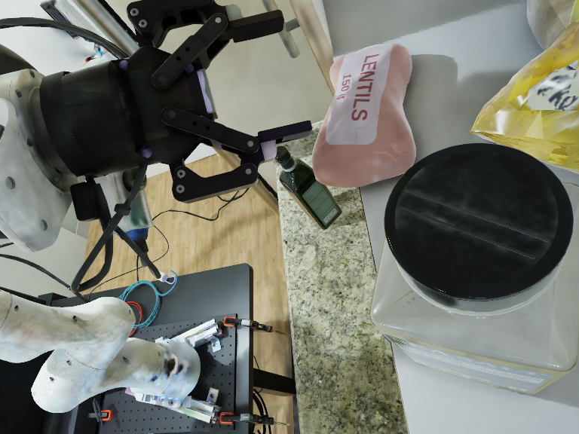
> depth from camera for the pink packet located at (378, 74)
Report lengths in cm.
33.6 cm
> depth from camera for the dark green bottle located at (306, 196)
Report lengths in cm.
94.3 cm
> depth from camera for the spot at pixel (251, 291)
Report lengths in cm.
124.3 cm
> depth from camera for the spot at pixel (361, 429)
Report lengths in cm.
86.4 cm
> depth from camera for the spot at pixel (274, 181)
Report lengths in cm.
134.9 cm
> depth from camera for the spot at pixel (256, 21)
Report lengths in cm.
28.7 cm
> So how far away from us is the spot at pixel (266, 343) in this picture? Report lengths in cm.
201.1 cm
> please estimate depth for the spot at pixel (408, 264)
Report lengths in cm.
13.5 cm
